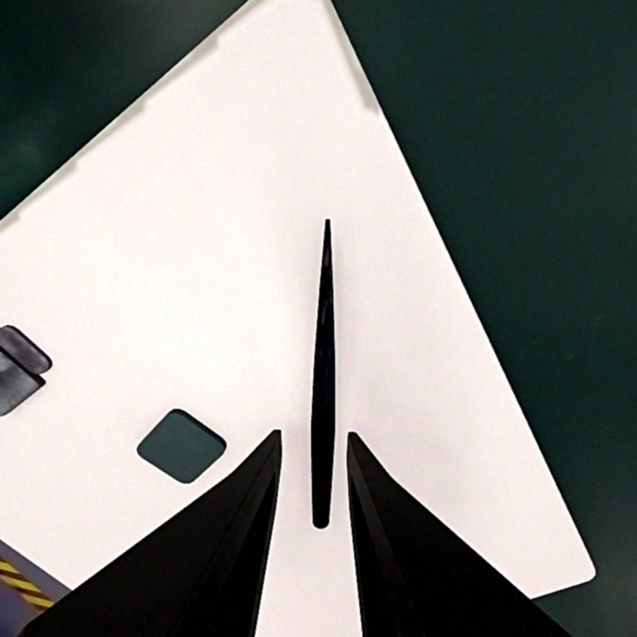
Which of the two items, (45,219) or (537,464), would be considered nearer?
(45,219)

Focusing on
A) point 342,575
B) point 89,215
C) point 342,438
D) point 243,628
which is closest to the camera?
point 243,628

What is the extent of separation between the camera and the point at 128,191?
0.090m

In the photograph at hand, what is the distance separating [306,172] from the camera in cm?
8.7

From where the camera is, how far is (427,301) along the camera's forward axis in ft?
0.328

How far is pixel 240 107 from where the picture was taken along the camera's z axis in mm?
82

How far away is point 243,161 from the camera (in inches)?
3.39

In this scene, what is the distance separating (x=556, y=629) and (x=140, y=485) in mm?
157

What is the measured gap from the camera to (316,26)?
0.247 ft

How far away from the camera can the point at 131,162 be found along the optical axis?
0.285 feet

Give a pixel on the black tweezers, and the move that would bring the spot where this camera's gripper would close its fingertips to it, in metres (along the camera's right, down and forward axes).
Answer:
(323, 464), offset (0.004, 0.013, 0.009)

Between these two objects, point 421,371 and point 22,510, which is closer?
point 421,371

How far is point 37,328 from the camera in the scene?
106mm

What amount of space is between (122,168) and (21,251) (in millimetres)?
50

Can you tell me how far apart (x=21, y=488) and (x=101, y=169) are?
158 mm

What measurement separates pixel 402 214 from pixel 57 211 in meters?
0.116

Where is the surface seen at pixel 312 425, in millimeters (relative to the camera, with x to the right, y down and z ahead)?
(-2, 42, 108)

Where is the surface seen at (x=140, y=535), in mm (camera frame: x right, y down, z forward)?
(-93, 114, 143)
